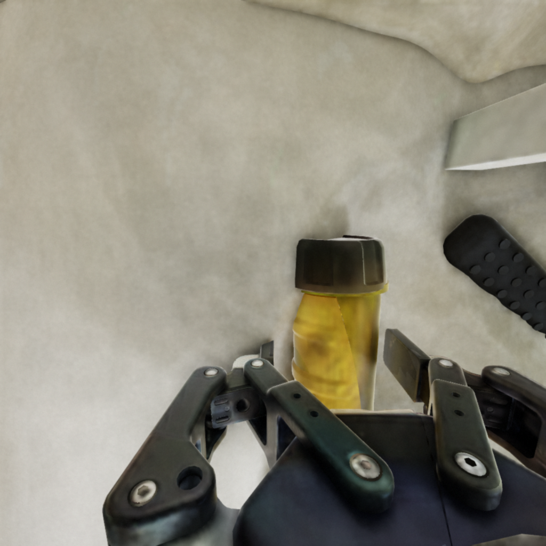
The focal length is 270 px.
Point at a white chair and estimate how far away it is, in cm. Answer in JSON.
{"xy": [502, 125], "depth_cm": 14.2}
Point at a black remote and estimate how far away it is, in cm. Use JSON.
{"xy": [475, 257], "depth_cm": 19.0}
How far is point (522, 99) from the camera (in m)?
0.131
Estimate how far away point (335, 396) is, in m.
0.137
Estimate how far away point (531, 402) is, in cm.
9.2
